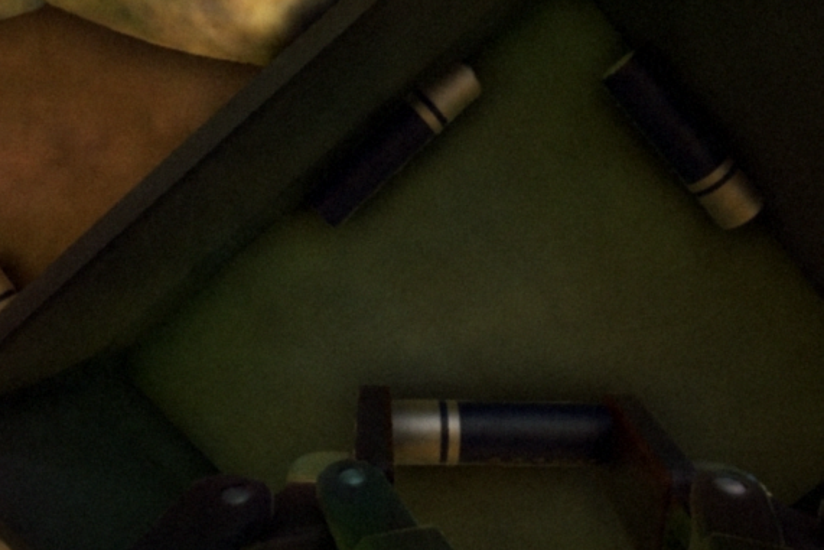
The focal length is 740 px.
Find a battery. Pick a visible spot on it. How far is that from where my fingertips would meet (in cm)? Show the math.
Where the fingertips would meet: pixel (491, 424), depth ~ 17.0 cm
Battery: pixel (484, 422), depth ~ 15.9 cm
Ahead = object depth - fingertip depth = 15.9 - 17.0 = -1.1 cm
Right of the fingertips ~ -0.4 cm
Down from the fingertips ~ -0.3 cm
Distance = sqrt(ahead**2 + right**2 + down**2) = sqrt((-1.1)**2 + (-0.4)**2 + (-0.3)**2) = 1.2 cm
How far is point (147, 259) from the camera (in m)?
0.14
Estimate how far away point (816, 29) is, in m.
0.12
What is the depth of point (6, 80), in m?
0.17
